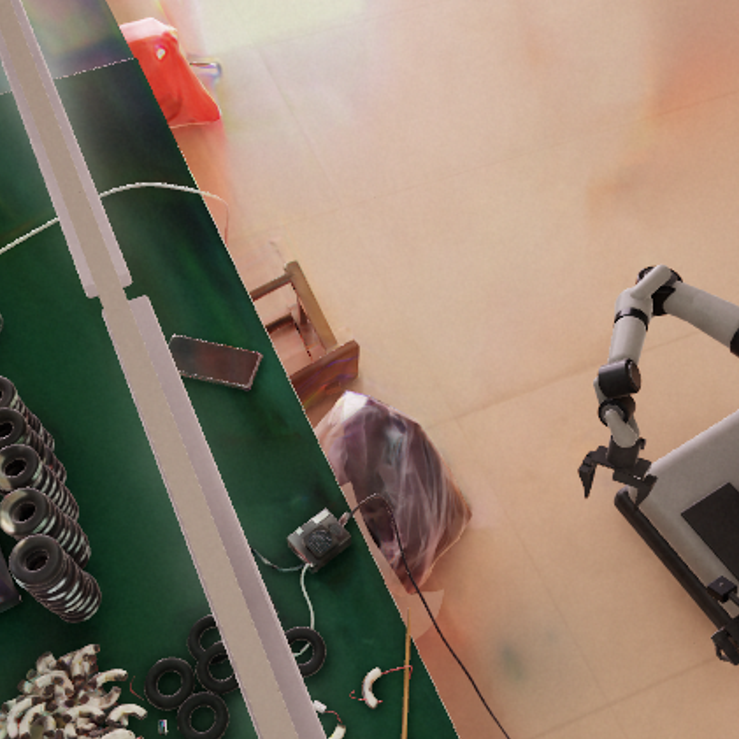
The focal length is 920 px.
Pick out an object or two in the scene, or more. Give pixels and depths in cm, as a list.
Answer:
- wooden seat (318,383): 237.0 cm

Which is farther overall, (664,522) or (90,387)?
(664,522)

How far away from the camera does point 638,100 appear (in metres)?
3.098

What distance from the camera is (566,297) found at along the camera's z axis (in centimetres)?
264.7

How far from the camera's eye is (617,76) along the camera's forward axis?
3.164 m

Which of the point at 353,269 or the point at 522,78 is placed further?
the point at 522,78

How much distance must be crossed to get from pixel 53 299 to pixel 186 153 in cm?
136.4

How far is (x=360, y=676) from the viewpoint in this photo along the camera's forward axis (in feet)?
4.369

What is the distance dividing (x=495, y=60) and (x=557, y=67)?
0.210 metres

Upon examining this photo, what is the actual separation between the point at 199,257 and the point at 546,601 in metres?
1.130

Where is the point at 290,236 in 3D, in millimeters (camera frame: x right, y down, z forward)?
(-235, -395, 2769)

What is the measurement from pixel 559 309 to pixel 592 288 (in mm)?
129

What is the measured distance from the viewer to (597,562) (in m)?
2.207

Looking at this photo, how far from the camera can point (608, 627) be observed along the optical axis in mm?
2119

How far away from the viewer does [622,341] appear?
1692mm

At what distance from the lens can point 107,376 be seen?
161.5cm

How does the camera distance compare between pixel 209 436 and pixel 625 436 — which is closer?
pixel 209 436

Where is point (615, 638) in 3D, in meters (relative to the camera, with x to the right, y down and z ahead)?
(0.568, 0.621, 2.106)
